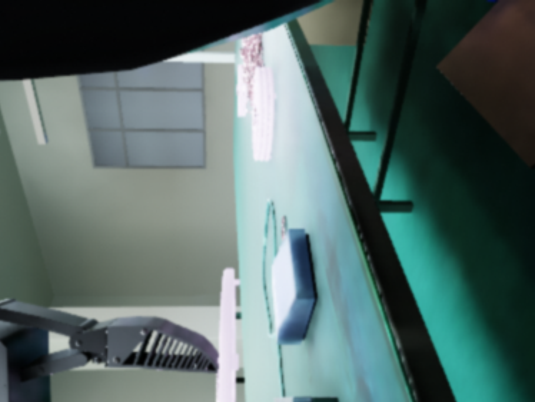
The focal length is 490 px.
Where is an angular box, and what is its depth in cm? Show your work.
Position in the image: (298, 316)
Opposite edges: (294, 228), (294, 344)
Size in the image = 344 - 228 = 116 px
True size: about 11.0 cm
Distance from the camera = focal length * true size / size in the image = 490 * 11.0 / 116 = 46.5 cm
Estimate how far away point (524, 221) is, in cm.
132.7
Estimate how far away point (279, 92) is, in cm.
66.8
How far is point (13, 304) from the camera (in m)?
0.273
